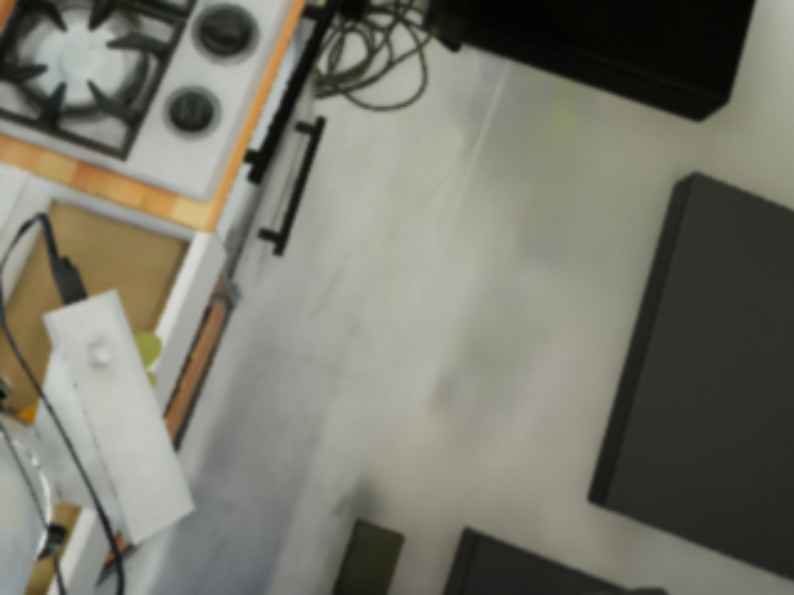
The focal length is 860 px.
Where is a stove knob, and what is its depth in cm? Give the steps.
Pixel: (222, 38)
Edge pixels: (200, 33), (249, 33)
Size in pixels = 249 - 200 = 49 px
True size: about 4.2 cm
Distance = focal length * true size / size in pixels = 860 * 4.2 / 49 = 73.7 cm
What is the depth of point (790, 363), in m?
1.285
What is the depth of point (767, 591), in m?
1.269
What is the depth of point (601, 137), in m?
1.435
